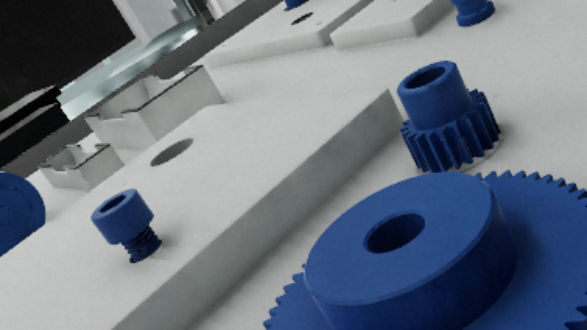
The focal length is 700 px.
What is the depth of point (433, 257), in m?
0.101
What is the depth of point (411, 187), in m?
0.122
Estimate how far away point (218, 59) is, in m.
0.392
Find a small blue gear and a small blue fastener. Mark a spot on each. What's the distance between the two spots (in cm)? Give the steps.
Small blue gear: pixel (456, 134), depth: about 16.1 cm
Small blue fastener: pixel (120, 221), depth: about 16.5 cm
Gap across the image: about 8.1 cm
Depth gap = 16.5 - 16.1 = 0.4 cm
Straight-line distance = sqrt(gap across the image^2 + depth gap^2) = sqrt(8.1^2 + 0.4^2) = 8.1 cm
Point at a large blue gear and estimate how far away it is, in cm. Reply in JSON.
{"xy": [517, 315], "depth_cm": 9.9}
